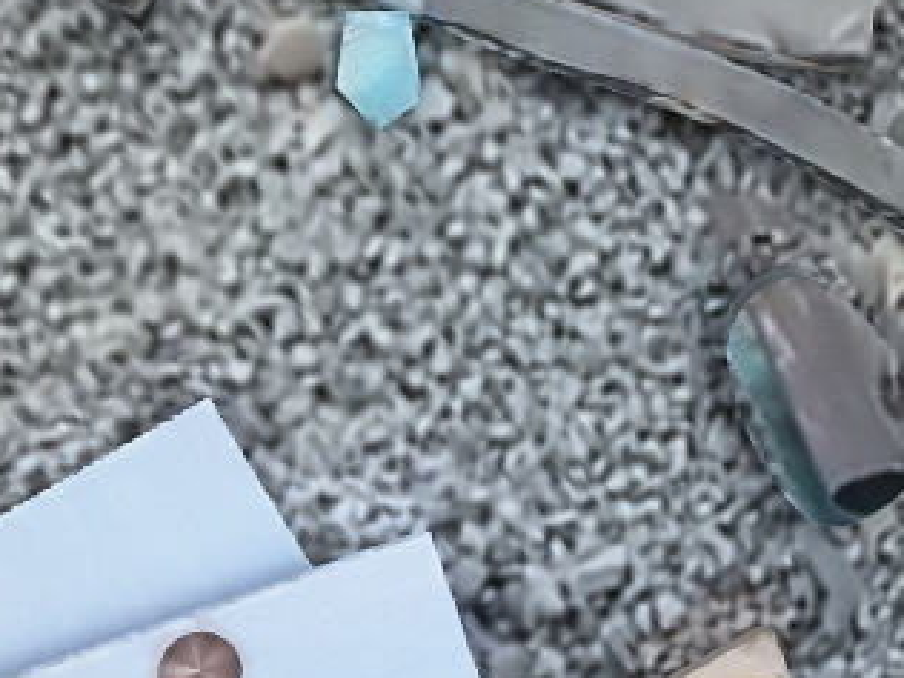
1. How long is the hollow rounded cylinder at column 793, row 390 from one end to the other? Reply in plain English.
Roughly 102 mm at its longest.
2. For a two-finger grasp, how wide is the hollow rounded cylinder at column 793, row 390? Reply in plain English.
69 mm or so.
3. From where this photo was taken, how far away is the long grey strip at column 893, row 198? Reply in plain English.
The camera is 708 mm from the long grey strip at column 893, row 198.
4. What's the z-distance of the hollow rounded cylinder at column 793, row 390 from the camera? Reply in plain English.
About 685 mm from the camera.
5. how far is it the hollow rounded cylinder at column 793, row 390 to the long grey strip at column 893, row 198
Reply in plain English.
Close to 91 mm.
